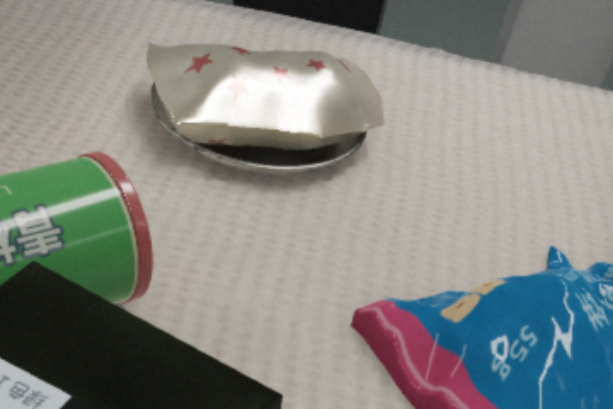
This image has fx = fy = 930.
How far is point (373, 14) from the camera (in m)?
0.86
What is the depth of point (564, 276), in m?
0.45
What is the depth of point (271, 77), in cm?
56.0
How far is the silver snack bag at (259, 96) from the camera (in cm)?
59.8
